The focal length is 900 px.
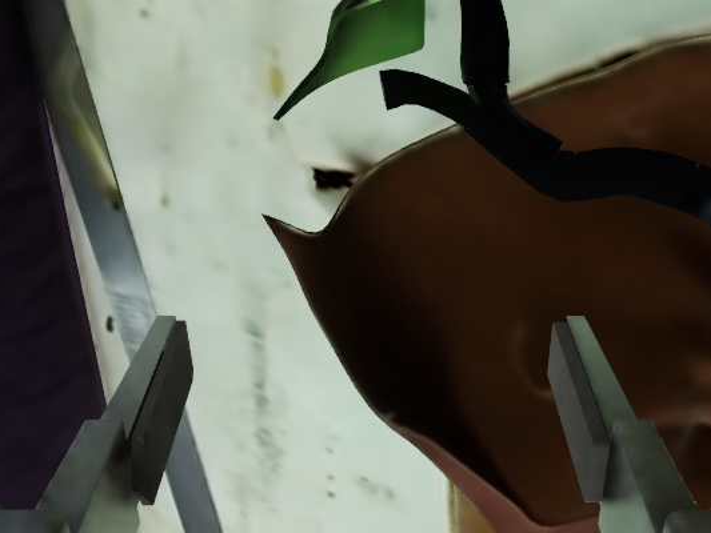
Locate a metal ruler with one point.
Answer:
[59,72]

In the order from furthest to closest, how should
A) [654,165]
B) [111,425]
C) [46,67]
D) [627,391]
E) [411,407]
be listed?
[46,67]
[411,407]
[627,391]
[654,165]
[111,425]

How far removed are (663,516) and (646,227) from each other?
0.193m

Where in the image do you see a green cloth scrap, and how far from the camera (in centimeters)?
[382,37], 29.7 centimeters

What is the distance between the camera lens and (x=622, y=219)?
316mm

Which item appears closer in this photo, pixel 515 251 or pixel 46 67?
pixel 515 251

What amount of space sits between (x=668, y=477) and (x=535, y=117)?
0.197 meters

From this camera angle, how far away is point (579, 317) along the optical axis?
195 mm

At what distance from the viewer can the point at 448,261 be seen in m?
0.353

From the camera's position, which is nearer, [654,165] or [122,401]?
[122,401]

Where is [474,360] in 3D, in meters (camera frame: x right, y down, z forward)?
(0.046, 0.036, 0.344)

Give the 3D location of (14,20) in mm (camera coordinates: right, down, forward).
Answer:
(-164, -118, 436)

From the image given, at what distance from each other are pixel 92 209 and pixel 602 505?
38.9 centimetres

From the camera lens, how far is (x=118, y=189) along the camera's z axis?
477mm

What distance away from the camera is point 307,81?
28.8 centimetres

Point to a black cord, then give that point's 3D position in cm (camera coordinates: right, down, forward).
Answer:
(491,32), at (4.5, -7.7, 29.4)

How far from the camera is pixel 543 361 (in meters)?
0.327

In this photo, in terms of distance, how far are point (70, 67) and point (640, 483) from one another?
380 mm

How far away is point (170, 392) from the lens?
7.14 inches

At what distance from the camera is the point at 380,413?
32.8 cm
